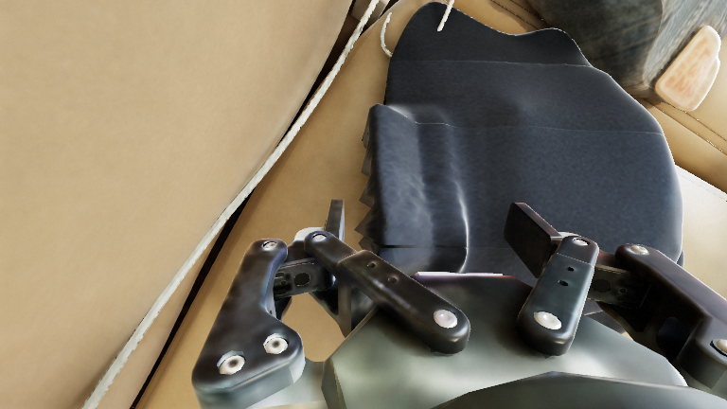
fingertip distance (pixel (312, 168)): 0.119 m.
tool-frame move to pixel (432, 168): 0.008 m right, 0.016 m up, 0.018 m forward.
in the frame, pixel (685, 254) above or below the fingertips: Below.
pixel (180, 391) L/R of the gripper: Left.
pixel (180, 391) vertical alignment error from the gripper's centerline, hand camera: 0.218 m down.
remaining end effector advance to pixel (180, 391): 0.029 m.
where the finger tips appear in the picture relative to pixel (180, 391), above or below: Above.
